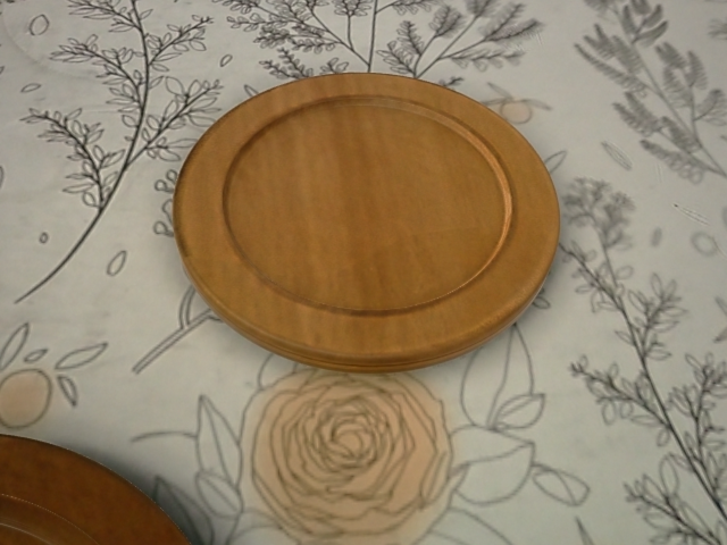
Is the distance from the camera to pixel (620, 486) smaller than the distance from the camera to the light brown coaster at (394, 177)?
A. No
B. Yes
B

Pixel (167, 337) and the light brown coaster at (394, 177): distance?
A. 6.5 cm
B. 49.5 cm
C. 12.8 cm
D. 25.2 cm
A

Now determine: pixel (50, 279) or pixel (144, 475), which is farther from the camera?
A. pixel (144, 475)
B. pixel (50, 279)
B

What's the depth of pixel (558, 63) in this frame?
A. 207.4 cm
B. 95.7 cm
C. 20.4 cm
D. 44.1 cm
C

From the camera's point of view, is pixel (424, 543) or pixel (167, 337) farther away?
A. pixel (167, 337)
B. pixel (424, 543)
A

